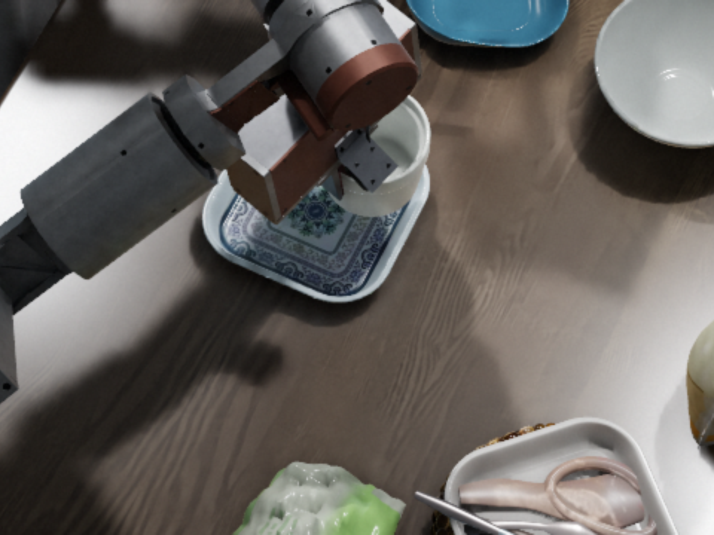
| sensor-to-surface at <494, 45> distance (feet) | 7.4 |
| sensor-to-large white bowl at <668, 45> distance (feet) | 7.5 |
| sensor-to-surface at <18, 422> distance (feet) | 7.0 |
| sensor-to-surface at <347, 287> distance (feet) | 7.2 |
| sensor-to-surface at <444, 45> distance (feet) | 7.5 |
| sensor-to-surface at <482, 391> distance (feet) | 7.1 |
| camera-to-surface at <336, 297> distance (feet) | 7.1 |
